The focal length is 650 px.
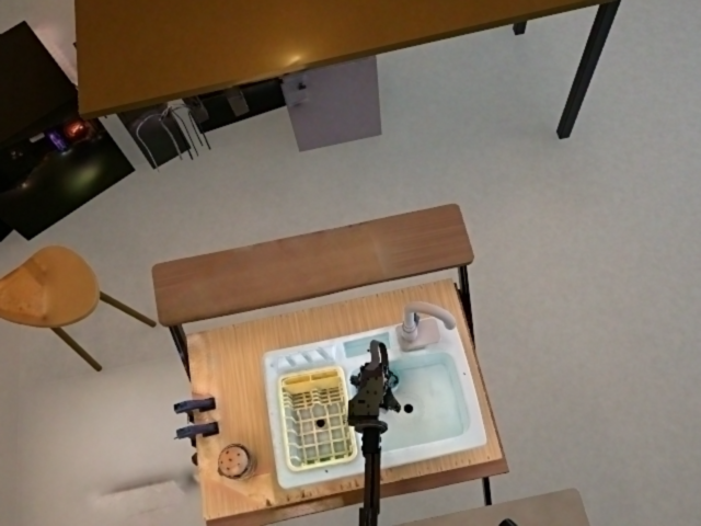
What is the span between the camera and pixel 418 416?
1.272 m

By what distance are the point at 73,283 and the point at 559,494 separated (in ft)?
4.491

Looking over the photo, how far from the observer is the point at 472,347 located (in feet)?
4.448

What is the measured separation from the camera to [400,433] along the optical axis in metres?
1.262

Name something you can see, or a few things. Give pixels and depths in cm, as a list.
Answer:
- brown spotted ball (236, 456): 120.9 cm
- stool (45, 277): 184.0 cm
- faucet spout (411, 315): 115.2 cm
- yellow dish rack (294, 379): 126.3 cm

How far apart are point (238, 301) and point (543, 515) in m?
0.720

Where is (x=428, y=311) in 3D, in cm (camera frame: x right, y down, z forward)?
(13.3, 8.3, 110.5)

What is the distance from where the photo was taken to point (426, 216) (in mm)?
1369

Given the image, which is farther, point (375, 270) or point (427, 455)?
point (375, 270)

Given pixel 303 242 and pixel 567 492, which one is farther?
pixel 303 242

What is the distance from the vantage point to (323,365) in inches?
49.99

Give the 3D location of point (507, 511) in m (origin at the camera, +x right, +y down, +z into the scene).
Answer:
(0.297, 0.470, 1.229)

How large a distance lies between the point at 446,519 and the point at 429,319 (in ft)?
1.247

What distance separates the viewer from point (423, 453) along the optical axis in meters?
1.187

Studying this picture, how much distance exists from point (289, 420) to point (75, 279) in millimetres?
904

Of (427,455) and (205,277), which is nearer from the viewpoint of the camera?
(427,455)

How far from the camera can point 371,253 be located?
4.414ft

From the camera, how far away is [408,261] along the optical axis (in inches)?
52.41
